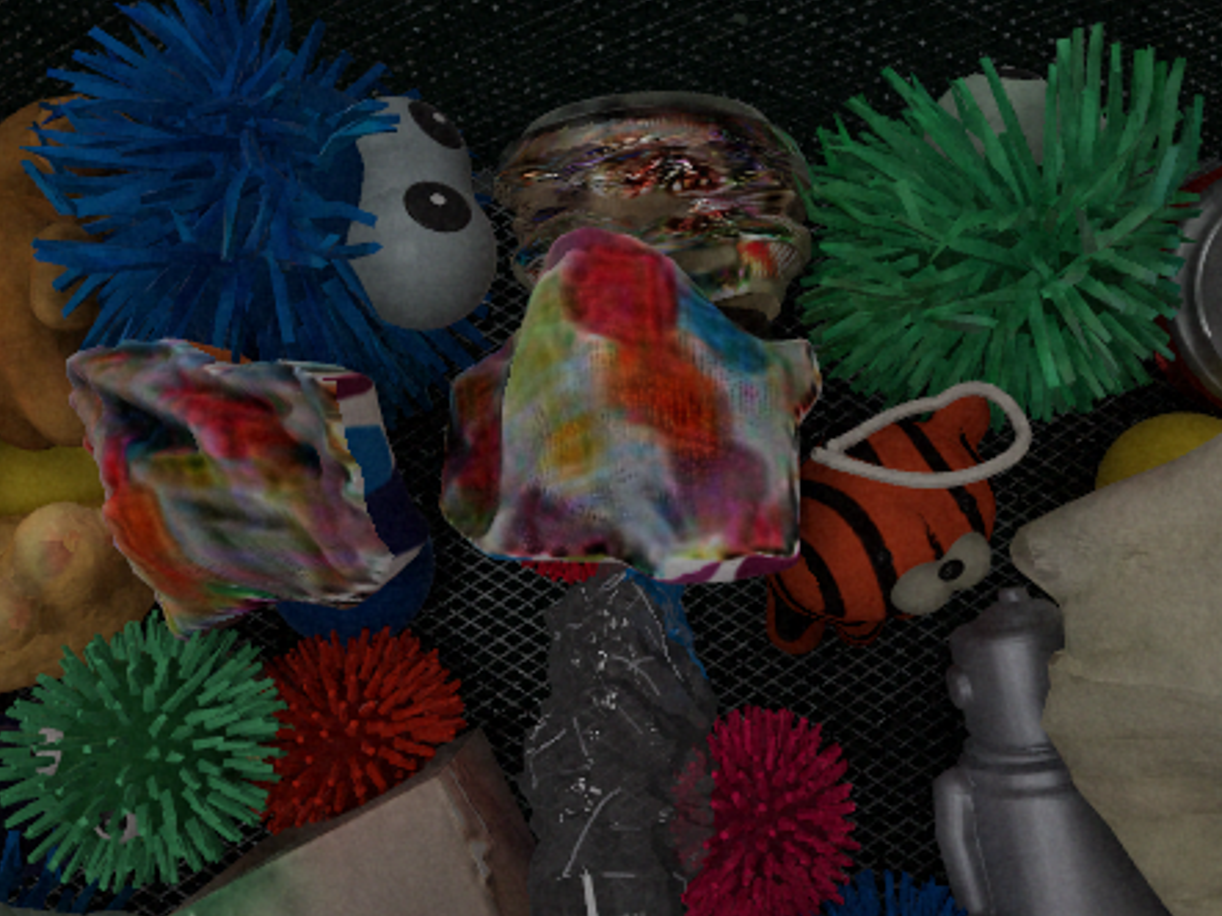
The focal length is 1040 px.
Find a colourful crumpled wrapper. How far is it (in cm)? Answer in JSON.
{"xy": [268, 514], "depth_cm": 15.8}
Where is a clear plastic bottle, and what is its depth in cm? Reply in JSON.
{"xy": [622, 787], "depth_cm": 15.9}
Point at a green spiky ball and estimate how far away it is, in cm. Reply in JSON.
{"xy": [969, 282], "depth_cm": 17.6}
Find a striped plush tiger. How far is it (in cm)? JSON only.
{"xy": [906, 539], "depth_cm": 16.5}
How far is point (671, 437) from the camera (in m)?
0.155
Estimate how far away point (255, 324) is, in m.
0.174
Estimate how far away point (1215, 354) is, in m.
0.202
